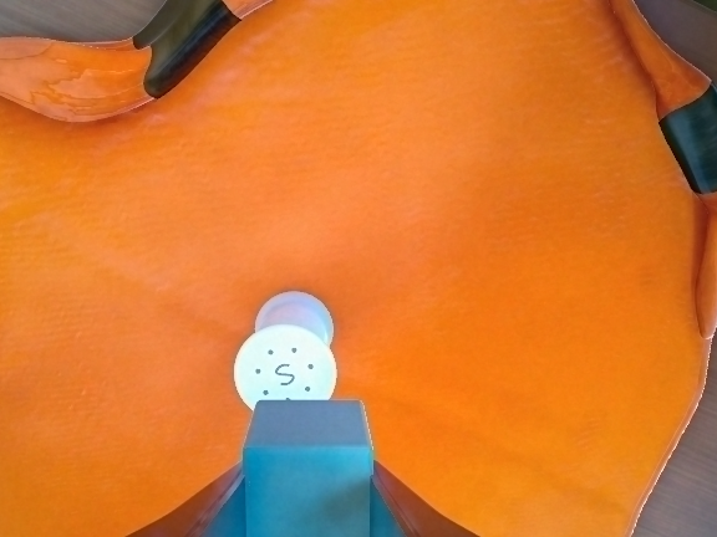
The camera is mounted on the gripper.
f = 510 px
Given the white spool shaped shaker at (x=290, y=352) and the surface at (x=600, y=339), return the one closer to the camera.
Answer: white spool shaped shaker at (x=290, y=352)
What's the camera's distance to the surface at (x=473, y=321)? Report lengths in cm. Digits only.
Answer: 19.8
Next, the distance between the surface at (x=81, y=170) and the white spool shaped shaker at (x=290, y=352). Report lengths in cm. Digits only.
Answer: 10.6
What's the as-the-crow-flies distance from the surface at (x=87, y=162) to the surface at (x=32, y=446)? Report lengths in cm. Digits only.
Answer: 11.4
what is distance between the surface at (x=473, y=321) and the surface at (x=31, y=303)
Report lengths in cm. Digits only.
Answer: 16.7
